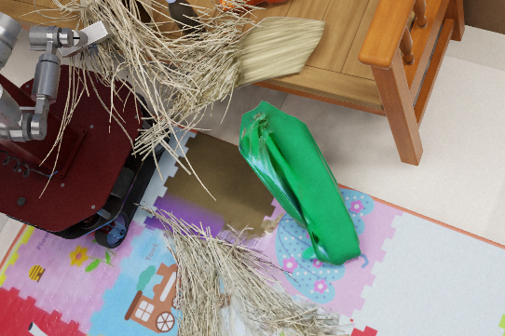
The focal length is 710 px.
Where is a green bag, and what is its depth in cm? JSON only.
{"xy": [280, 168], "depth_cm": 211.8}
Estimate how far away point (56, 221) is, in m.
2.166
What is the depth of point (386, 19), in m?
1.679
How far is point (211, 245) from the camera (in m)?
2.323
